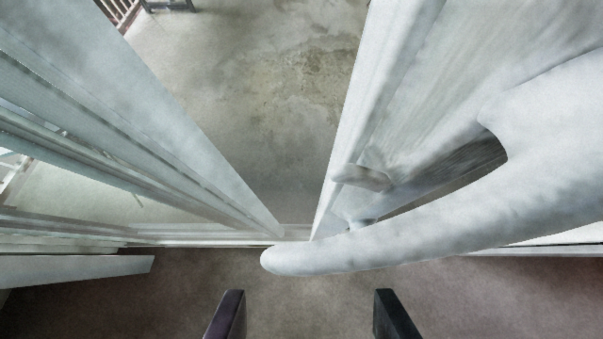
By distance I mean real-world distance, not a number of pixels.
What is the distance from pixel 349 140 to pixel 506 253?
107.3cm

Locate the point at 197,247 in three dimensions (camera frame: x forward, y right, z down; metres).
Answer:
(1.056, -0.586, 0.438)

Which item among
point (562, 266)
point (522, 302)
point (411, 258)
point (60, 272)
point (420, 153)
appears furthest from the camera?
point (562, 266)

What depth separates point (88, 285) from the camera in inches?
39.02

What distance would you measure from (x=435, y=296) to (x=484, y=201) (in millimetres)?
1278

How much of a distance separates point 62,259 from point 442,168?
1067 millimetres

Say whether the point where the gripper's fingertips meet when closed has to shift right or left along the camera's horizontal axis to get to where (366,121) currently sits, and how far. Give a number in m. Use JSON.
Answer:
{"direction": "right", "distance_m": 0.019}

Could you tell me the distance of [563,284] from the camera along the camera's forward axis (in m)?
0.941

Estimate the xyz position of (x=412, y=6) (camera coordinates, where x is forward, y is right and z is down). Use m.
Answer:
(0.036, 0.021, -0.031)

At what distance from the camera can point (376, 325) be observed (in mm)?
75

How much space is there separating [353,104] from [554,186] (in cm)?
6.2

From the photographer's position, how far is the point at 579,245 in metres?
0.544

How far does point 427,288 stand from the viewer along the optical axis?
0.949 metres

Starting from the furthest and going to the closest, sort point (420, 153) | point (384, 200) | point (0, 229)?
point (0, 229) → point (384, 200) → point (420, 153)

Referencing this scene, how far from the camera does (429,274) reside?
974 millimetres

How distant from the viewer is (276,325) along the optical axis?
903 millimetres

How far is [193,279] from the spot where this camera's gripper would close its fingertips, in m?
1.195

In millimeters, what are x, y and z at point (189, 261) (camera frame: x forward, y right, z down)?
(1027, -612, 503)

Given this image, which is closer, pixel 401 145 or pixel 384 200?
pixel 401 145

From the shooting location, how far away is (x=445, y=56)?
0.039 meters

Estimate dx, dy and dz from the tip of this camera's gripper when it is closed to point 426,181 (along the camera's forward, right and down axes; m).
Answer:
(-0.004, 0.048, -0.054)

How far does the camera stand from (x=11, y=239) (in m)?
0.645

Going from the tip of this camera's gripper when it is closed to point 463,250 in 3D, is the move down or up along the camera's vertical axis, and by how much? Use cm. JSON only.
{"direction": "up", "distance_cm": 4.7}

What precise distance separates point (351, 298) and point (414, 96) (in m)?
1.133

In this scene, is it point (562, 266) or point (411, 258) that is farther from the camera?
point (562, 266)

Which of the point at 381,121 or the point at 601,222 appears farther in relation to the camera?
the point at 601,222

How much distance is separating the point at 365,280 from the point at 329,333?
0.971 feet
